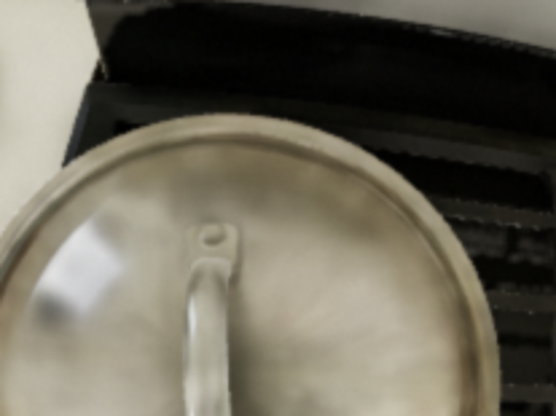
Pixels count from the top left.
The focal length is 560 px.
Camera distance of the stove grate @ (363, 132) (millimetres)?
326 millimeters
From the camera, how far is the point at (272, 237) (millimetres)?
190 millimeters
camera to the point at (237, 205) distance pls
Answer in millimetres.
197 millimeters
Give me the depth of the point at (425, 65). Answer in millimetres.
312 millimeters
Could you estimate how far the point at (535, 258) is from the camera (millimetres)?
343 millimeters
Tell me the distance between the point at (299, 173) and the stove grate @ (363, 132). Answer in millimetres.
127 millimeters
